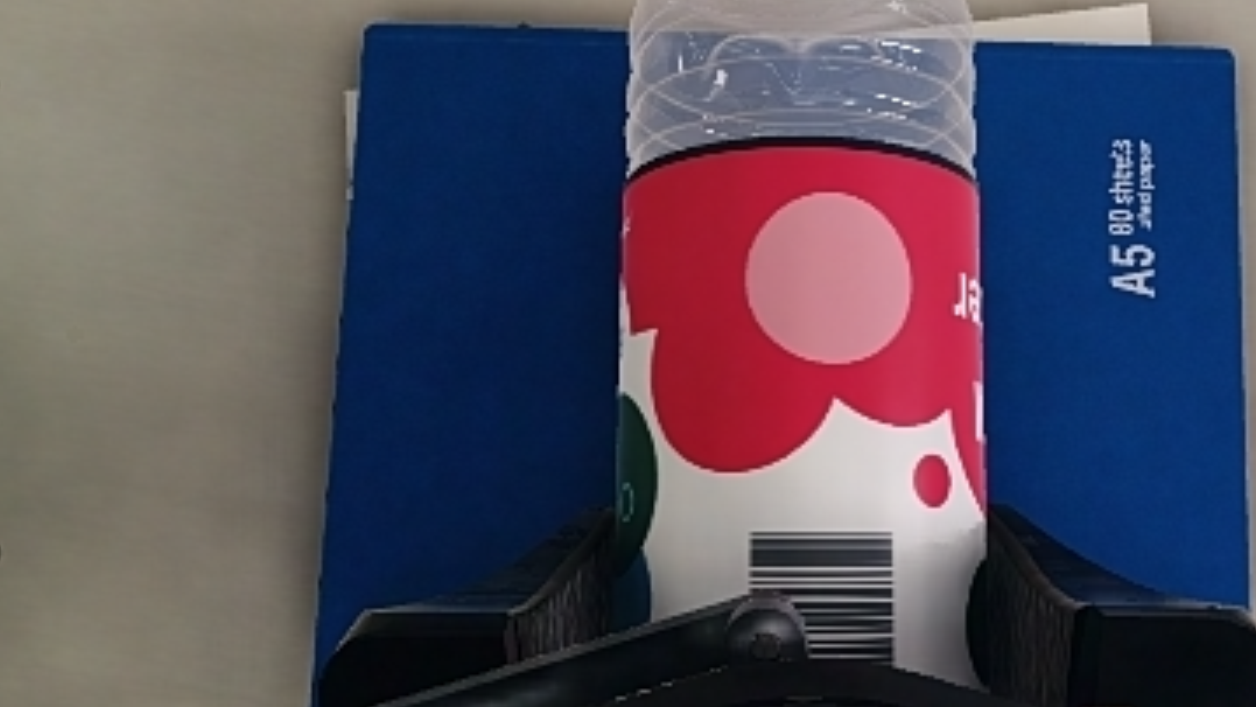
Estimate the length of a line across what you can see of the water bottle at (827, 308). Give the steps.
Real size: about 5.8 cm
Opposite edges: (620, 308), (978, 308)
Size in pixels = 978 - 620 = 358 px
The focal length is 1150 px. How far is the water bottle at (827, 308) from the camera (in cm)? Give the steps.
Distance from the camera = focal length * real size / size in pixels = 1150 * 5.8 / 358 = 18.6 cm
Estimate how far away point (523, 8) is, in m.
0.26
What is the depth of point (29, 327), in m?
0.25
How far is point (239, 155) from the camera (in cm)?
25.7
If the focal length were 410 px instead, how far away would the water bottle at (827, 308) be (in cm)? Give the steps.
Distance from the camera = focal length * real size / size in pixels = 410 * 5.8 / 358 = 6.6 cm
